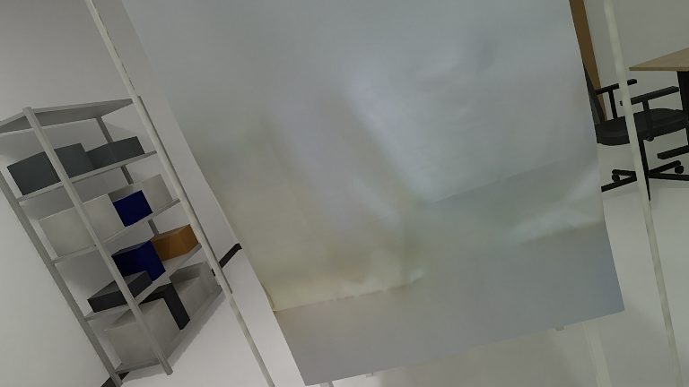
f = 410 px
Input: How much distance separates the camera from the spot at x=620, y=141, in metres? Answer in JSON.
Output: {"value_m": 2.46}
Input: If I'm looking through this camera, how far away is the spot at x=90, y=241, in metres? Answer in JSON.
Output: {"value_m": 2.49}
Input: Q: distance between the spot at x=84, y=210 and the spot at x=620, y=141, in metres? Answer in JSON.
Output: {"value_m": 3.20}
